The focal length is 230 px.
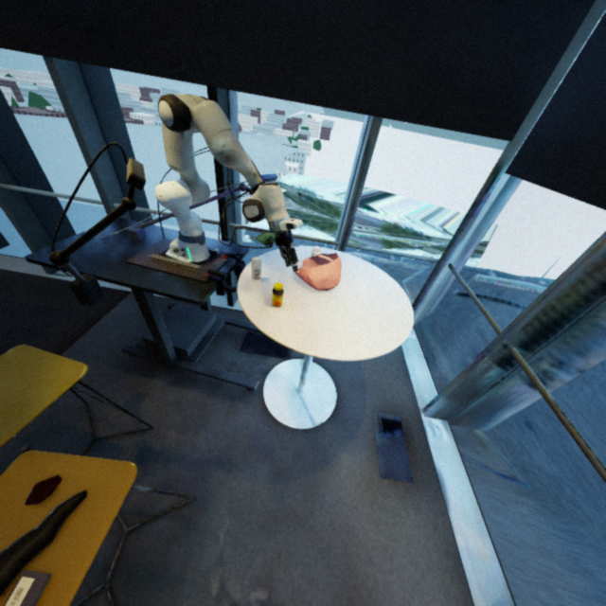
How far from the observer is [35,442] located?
1395 mm

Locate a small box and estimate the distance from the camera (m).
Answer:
(30, 582), 0.596 m

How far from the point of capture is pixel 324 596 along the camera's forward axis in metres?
1.107

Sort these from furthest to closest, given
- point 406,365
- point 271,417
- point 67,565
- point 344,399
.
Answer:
1. point 406,365
2. point 344,399
3. point 271,417
4. point 67,565

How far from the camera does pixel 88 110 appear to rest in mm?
1620

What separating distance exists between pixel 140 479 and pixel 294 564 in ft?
3.134

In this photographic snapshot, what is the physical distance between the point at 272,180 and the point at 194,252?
67.8 cm

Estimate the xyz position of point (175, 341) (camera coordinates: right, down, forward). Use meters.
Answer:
(-1.004, 0.302, 1.826)

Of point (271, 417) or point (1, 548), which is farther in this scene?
point (271, 417)

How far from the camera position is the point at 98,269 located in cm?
115.7

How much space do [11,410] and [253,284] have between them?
1042 mm

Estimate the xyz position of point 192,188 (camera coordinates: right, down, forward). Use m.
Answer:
(-0.504, -0.521, 1.058)

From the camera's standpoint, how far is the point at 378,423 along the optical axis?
1.767 meters

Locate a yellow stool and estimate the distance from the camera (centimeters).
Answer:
(87, 521), 69.7 centimeters

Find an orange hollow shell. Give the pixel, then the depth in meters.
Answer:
(329, 273), 1.118 meters

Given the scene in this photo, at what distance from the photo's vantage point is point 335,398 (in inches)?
73.51

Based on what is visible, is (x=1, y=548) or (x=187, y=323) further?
(x=187, y=323)

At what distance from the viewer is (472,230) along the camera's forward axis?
180.8cm

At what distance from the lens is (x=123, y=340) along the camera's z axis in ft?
6.597

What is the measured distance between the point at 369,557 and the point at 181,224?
6.476 ft
